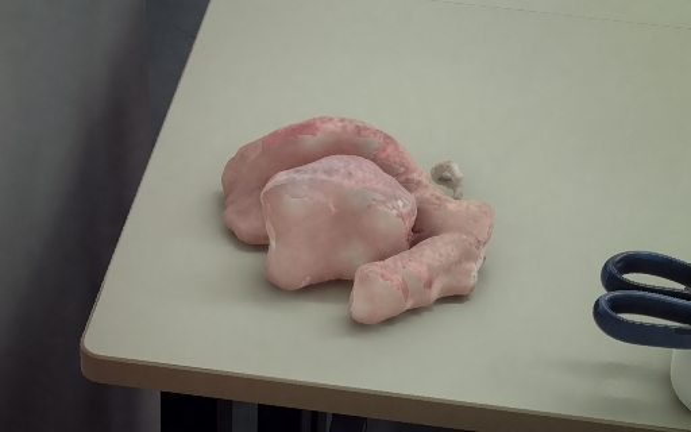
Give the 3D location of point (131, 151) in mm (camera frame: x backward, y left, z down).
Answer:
(-1903, 156, -47)

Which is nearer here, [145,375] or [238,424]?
[145,375]

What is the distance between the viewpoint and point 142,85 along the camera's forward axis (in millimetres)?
1922

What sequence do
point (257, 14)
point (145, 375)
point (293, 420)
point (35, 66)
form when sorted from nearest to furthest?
point (145, 375) → point (35, 66) → point (257, 14) → point (293, 420)

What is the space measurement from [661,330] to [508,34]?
38.5 cm

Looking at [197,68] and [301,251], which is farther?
[197,68]

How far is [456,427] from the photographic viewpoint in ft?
4.563

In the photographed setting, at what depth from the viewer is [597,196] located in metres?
1.537

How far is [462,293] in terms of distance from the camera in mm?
1451

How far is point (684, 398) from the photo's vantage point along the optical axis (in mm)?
1383

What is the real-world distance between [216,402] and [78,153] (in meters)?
0.349

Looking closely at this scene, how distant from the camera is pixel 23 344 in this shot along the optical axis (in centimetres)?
161.1

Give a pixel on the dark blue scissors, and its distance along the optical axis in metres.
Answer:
[609, 308], 1.355 metres

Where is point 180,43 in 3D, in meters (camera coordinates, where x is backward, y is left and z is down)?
(-3.092, 0.196, -0.204)

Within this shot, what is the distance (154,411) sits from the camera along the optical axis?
209.1cm

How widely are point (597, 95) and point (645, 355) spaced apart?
0.841ft

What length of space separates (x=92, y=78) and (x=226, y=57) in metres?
0.137

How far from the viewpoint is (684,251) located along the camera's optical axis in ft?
4.909
